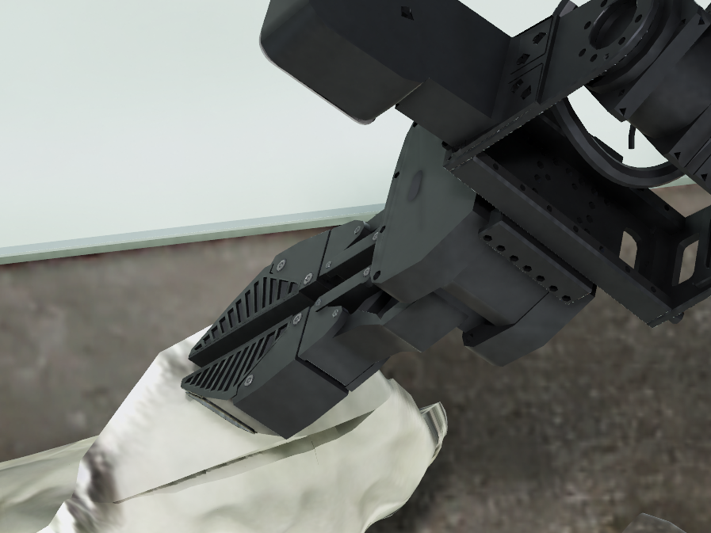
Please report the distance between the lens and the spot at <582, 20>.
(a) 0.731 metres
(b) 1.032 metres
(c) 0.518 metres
b
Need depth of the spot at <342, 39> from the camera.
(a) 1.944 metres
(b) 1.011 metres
b
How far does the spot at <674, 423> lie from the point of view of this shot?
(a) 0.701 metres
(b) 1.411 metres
b
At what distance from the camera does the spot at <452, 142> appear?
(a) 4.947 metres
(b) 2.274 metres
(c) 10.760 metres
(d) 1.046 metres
d
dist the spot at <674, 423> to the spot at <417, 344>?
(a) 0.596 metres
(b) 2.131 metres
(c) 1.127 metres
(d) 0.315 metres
d
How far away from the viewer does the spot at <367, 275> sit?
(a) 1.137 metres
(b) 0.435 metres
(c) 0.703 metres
a
